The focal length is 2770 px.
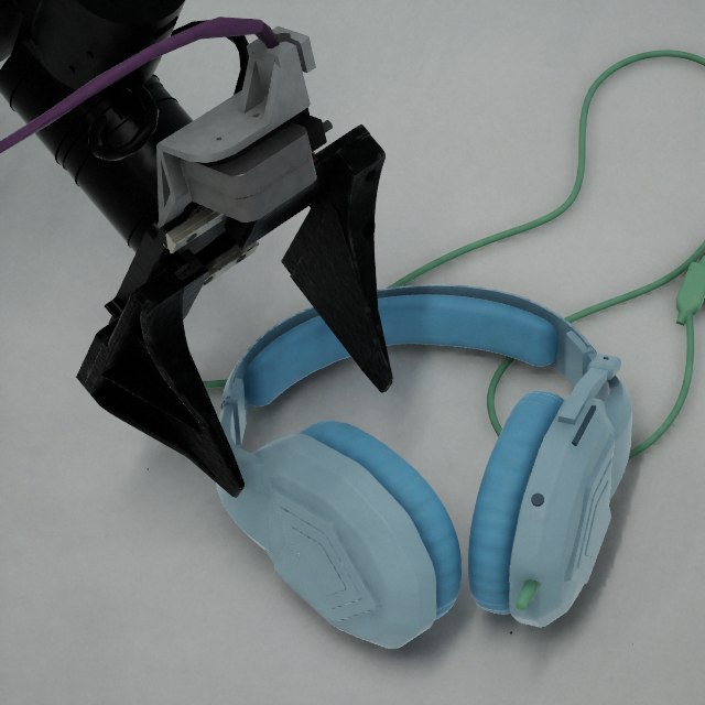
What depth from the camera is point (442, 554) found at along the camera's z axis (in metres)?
1.200

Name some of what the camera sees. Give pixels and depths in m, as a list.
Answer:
- light blue headphones (361, 494): 1.192 m

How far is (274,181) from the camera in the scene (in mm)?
1110

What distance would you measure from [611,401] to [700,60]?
293 millimetres

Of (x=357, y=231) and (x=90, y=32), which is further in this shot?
(x=357, y=231)

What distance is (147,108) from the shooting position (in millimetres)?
1156

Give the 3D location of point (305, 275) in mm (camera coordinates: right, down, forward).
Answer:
(-21, -35, 1257)

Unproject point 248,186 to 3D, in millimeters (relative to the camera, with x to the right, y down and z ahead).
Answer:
(-41, -66, 1101)

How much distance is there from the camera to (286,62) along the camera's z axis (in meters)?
1.109

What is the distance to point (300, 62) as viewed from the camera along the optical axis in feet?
3.656

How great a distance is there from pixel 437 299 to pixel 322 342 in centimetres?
6.1

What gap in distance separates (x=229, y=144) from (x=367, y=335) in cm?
16.3

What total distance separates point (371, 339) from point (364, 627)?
0.128m

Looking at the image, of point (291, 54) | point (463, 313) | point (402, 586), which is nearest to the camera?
point (291, 54)

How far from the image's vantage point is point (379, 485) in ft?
3.926

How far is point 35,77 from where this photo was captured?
1.196 meters

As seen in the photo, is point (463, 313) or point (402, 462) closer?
point (402, 462)

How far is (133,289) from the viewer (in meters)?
1.201
